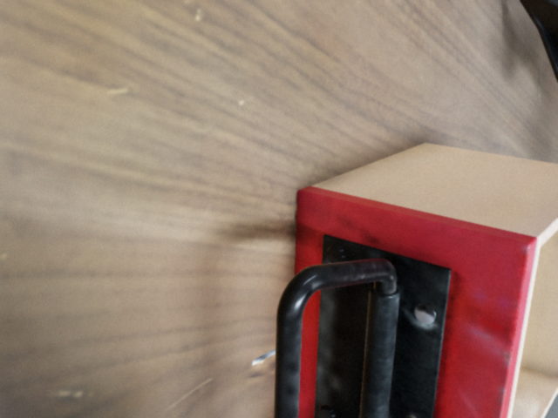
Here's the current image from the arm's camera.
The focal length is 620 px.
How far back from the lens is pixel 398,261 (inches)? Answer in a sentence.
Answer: From the lens, pixel 398,261 is about 8.7 in away.
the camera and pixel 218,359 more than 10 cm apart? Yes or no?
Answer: yes
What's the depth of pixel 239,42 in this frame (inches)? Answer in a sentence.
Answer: The z-distance from the camera to pixel 239,42 is 7.8 in.
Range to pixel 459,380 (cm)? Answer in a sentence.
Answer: Pixel 459,380 is at a depth of 21.8 cm.
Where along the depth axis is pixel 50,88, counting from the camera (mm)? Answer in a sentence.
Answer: Pixel 50,88 appears at a camera distance of 147 mm.
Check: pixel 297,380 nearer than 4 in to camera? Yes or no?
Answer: no
